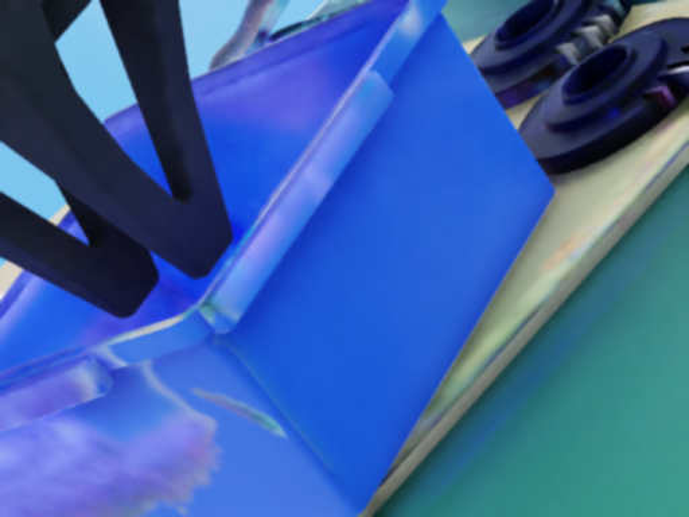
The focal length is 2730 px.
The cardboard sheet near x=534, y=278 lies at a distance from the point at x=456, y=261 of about 17 mm.
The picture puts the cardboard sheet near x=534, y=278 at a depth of 570 mm.
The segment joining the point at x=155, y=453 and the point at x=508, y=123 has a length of 111 mm.
